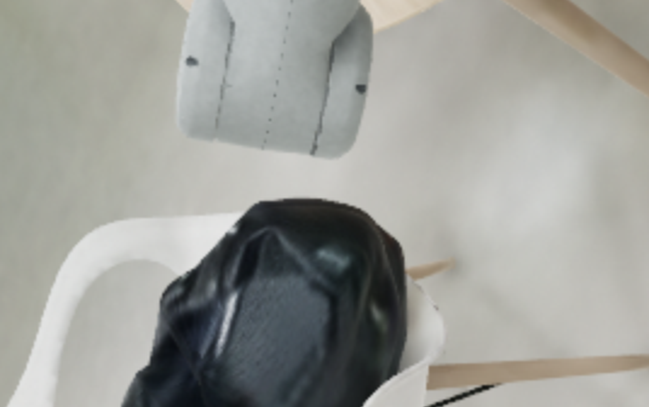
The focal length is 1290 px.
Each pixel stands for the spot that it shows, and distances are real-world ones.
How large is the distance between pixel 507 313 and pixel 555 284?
0.106m

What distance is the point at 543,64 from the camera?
2.107m

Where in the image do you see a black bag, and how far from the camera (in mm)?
(265, 381), 1512 mm

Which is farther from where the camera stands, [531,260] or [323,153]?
[531,260]

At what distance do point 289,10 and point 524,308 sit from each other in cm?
140.3

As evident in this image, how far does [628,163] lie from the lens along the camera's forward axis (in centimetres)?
195.1

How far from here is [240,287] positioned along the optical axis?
1536 mm

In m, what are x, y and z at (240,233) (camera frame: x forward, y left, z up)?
(1.541, 0.098, -0.035)

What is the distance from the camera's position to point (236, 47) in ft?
2.451

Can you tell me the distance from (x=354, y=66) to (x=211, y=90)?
8.5 centimetres

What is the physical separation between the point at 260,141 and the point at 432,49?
1.561 m

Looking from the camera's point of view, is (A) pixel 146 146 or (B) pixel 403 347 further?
(A) pixel 146 146

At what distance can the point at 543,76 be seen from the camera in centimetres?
210.3

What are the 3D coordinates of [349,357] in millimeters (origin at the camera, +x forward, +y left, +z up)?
(1466, -29, -172)

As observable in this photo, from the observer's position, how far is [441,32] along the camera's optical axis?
2.295 metres

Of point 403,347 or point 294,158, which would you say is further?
point 294,158

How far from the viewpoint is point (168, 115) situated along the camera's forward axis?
113.87 inches

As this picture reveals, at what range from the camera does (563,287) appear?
2009 millimetres
